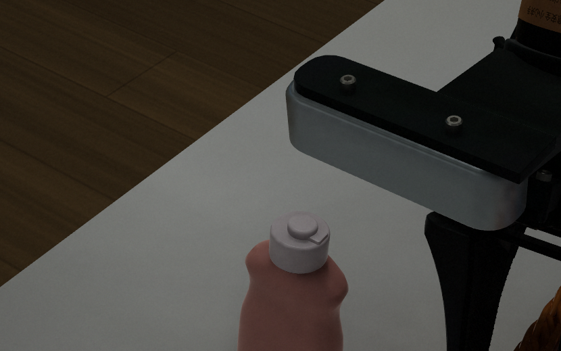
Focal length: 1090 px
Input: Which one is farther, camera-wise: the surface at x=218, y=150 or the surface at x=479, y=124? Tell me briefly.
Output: It's the surface at x=218, y=150.
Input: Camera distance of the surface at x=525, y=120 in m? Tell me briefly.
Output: About 0.341m from the camera.
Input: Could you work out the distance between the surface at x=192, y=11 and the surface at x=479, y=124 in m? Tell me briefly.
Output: Just about 1.983m.
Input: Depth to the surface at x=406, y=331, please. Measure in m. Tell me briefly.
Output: Depth: 0.565m.
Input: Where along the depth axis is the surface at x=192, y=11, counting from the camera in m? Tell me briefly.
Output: Approximately 2.281m.
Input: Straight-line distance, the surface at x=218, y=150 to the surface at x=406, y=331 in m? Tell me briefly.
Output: It comes to 0.180m.
